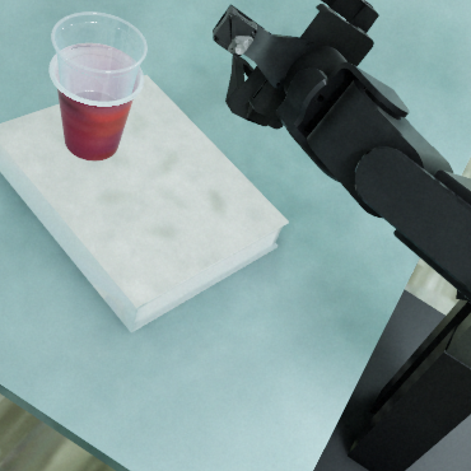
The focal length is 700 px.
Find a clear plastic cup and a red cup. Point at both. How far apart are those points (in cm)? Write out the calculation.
Clear plastic cup: at (106, 43), depth: about 57.9 cm
Red cup: at (82, 120), depth: about 56.7 cm
Difference in the image plane: about 6.8 cm
Depth difference = 57.9 - 56.7 = 1.2 cm
Straight-line distance = sqrt(difference in the image plane^2 + depth difference^2) = sqrt(6.8^2 + 1.2^2) = 6.9 cm
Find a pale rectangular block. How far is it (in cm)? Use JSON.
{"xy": [162, 248], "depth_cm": 58.0}
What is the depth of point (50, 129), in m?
0.624
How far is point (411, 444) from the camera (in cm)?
100.8
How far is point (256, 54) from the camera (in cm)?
54.4
